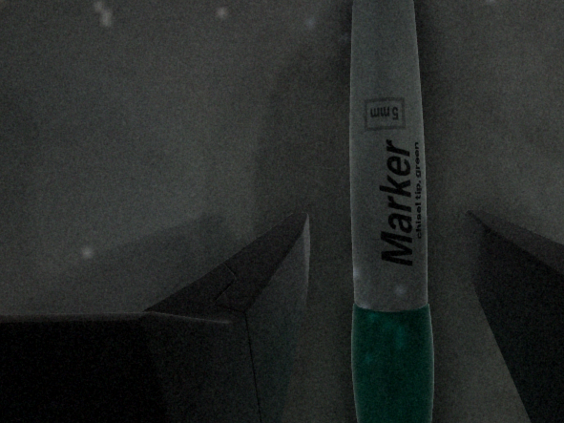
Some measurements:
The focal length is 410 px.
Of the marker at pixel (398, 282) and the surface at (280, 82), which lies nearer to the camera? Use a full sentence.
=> Of the two, the marker at pixel (398, 282) and the surface at (280, 82), the one nearest the camera is the marker at pixel (398, 282).
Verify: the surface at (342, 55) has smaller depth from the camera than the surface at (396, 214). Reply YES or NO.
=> NO
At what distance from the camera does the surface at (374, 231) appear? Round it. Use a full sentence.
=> The surface at (374, 231) has a depth from the camera of 0.10 m.
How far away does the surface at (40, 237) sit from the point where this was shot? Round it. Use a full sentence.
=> Relative to the camera, the surface at (40, 237) sits at a depth of 0.10 m.
